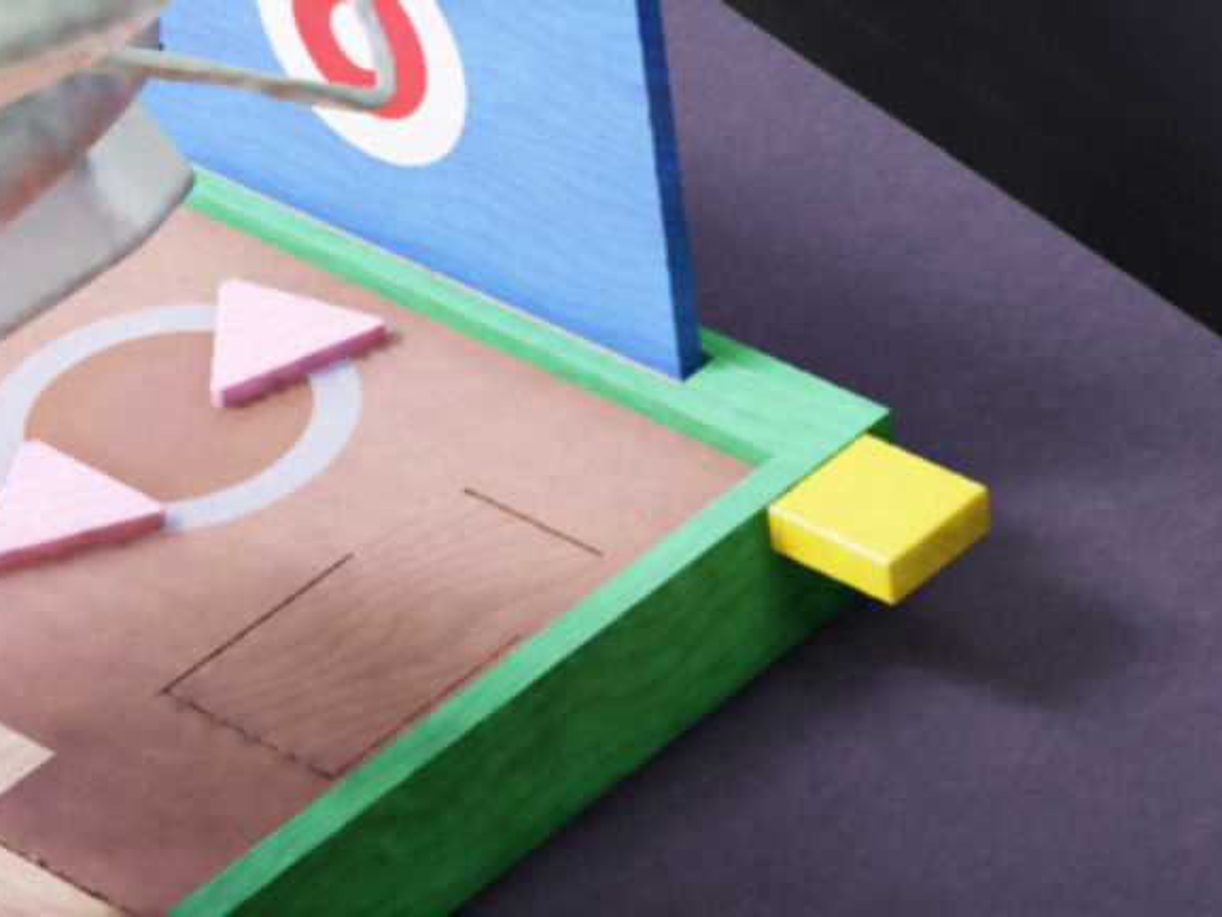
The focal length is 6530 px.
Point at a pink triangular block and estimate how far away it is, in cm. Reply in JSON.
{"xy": [268, 319], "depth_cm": 139.8}
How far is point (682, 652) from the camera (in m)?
1.324
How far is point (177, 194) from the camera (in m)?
1.171
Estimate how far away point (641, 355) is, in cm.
137.4
